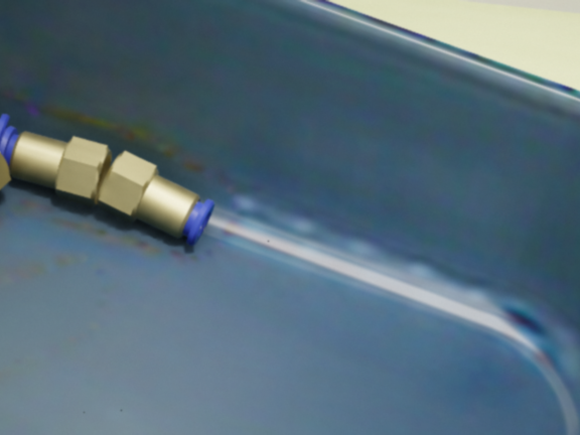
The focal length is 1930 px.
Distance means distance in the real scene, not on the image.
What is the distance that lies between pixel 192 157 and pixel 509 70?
0.284ft

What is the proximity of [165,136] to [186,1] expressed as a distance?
0.040 m

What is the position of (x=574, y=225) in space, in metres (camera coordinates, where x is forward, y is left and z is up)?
(0.475, -0.070, -0.002)

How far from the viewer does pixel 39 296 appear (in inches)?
18.44

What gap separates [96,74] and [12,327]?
0.230ft

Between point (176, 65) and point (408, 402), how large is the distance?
10.1 cm

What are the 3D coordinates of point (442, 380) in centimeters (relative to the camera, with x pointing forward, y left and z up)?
(47.7, -3.8, -4.0)

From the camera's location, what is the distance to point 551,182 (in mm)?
472

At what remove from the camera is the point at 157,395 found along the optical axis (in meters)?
0.455

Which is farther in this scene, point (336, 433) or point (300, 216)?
point (300, 216)

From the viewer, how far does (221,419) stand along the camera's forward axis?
45.4cm

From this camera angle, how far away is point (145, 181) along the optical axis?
1.581ft

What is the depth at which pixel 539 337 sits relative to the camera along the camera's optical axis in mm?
490

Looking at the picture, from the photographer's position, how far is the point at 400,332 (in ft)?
1.591

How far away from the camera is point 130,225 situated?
0.491 metres

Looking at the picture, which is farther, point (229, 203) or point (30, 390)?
point (229, 203)
